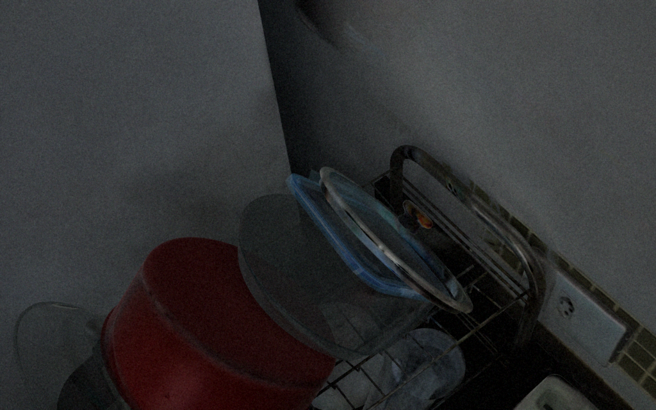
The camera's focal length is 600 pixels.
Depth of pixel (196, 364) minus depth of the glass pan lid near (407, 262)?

Around -7.7 cm, I think.

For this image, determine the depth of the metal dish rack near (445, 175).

Maybe 63.4 cm.

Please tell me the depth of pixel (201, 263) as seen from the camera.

The depth is 52.8 cm.

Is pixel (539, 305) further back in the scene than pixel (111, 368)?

Yes.

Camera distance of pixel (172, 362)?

Pixel (172, 362) sits about 44.2 cm away.

